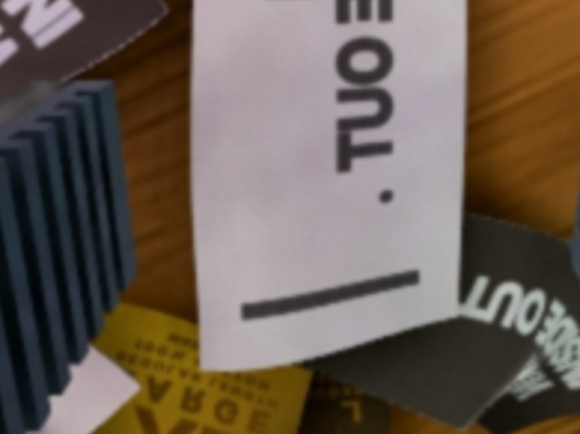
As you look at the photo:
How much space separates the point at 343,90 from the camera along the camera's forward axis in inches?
3.46

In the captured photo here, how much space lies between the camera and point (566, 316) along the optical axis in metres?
0.11

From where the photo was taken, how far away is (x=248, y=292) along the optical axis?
98mm

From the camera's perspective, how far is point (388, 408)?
0.409ft

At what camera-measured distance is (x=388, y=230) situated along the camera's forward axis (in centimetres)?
9.7

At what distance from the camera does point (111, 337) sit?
0.12 metres

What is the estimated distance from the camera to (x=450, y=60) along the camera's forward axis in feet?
0.29

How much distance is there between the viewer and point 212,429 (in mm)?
125
